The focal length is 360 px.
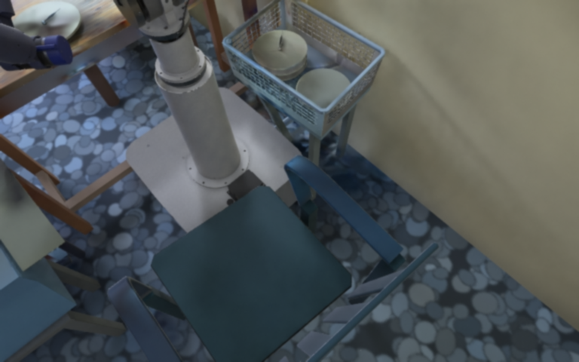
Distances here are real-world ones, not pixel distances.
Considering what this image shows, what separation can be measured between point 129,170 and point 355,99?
42.81 inches

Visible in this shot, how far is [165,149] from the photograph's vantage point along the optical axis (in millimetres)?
1479

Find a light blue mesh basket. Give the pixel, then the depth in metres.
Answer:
[357,78], 1.159 metres

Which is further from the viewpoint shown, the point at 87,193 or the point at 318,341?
the point at 87,193

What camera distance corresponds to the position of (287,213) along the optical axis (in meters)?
1.194

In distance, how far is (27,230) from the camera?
91.5 centimetres

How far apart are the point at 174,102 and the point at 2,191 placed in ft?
1.708

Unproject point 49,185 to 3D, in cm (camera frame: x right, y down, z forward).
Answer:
(-109.3, 1.9, 162.8)

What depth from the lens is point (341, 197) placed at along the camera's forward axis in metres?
0.968

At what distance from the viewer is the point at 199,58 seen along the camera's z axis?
97.9cm

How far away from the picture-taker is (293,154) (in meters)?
1.454

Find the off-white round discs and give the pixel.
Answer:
(275, 56)

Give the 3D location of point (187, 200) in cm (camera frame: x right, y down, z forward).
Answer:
(-39.2, 7.4, 137.0)

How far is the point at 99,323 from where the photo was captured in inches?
50.14

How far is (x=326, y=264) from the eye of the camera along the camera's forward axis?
3.652 feet

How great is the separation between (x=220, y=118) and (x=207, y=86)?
15.4 cm

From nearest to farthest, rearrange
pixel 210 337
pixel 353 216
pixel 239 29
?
pixel 353 216
pixel 210 337
pixel 239 29

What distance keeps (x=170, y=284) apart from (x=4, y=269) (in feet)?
1.349

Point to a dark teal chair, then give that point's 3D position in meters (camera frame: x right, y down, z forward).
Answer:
(234, 308), at (-0.164, 0.376, 1.059)
